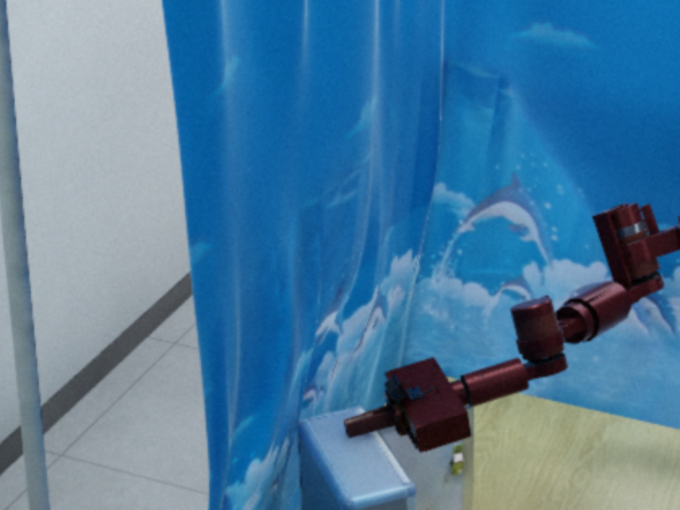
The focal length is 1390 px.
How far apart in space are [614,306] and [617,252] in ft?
0.356

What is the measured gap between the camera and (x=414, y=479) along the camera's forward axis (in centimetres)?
203.5

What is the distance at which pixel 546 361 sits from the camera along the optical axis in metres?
1.912

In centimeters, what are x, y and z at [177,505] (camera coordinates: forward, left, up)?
(340.9, 39.2, -60.7)

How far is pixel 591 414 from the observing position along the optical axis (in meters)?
2.456

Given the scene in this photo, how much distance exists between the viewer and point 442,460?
2.044m

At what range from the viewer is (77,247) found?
365.3cm

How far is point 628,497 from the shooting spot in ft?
7.362

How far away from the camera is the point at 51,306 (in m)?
3.590

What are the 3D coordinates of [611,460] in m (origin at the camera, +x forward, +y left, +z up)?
(2.335, -0.458, -0.347)

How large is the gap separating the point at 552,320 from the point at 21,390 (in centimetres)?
77.2

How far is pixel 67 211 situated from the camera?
3.574m

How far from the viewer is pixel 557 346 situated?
6.252 feet

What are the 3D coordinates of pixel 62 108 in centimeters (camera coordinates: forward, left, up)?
(345.7, 68.0, 36.1)
